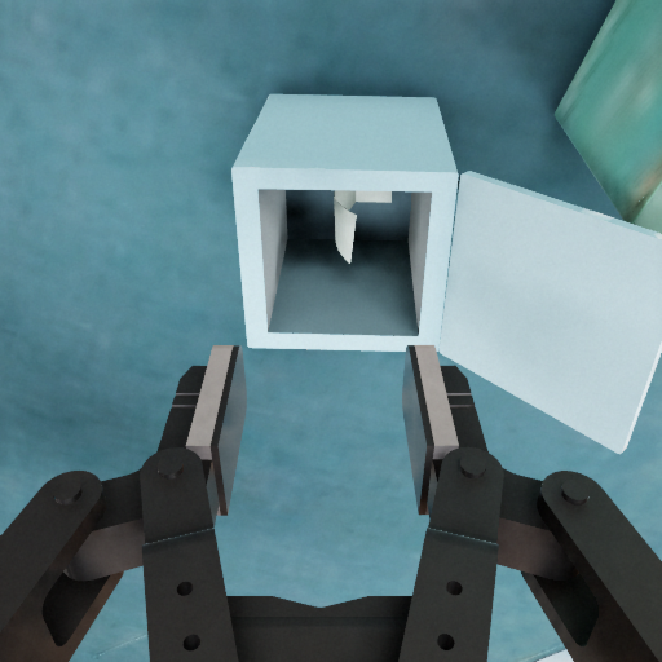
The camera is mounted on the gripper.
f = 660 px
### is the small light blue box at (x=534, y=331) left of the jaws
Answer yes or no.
No.

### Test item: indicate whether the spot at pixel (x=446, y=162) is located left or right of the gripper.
Right.

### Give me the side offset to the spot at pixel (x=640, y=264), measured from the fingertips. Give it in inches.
3.2 in right.

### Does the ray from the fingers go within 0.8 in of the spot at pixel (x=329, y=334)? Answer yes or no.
No.

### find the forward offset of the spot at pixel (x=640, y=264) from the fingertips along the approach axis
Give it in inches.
0.8 in.

